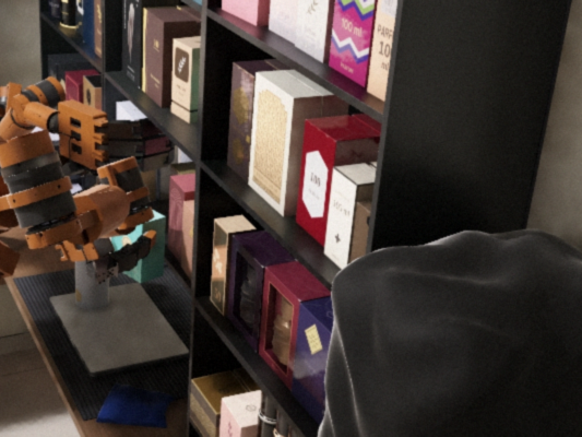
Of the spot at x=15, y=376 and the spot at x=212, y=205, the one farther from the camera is the spot at x=15, y=376.
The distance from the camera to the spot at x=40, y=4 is 9 feet.
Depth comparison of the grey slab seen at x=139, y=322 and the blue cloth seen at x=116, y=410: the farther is the grey slab.
